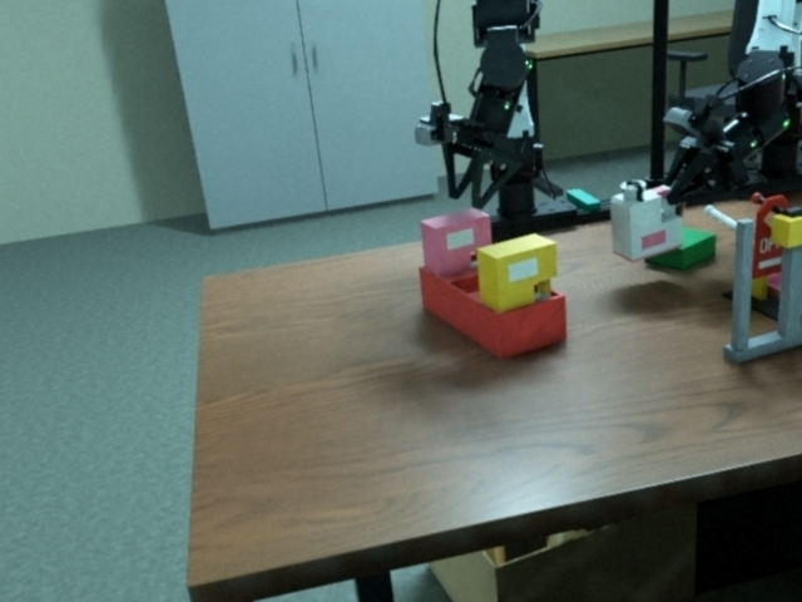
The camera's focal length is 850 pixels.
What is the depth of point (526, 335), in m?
1.03
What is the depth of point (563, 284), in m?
1.23
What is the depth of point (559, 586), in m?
1.49
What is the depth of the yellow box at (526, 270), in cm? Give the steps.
True size ≈ 9.7 cm
Opposite edges: (478, 282), (556, 263)
Size in pixels = sqrt((556 - 478)^2 + (282 - 263)^2) = 80 px
Distance from the camera = focal length * true size / size in pixels = 850 * 9.7 / 80 = 103.1 cm
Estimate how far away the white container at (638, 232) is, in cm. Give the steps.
True size ≈ 10.5 cm
Opposite edges: (643, 182), (648, 256)
Size in pixels = sqrt((648 - 643)^2 + (256 - 182)^2) = 74 px
Distance from the camera = focal length * true size / size in pixels = 850 * 10.5 / 74 = 120.6 cm
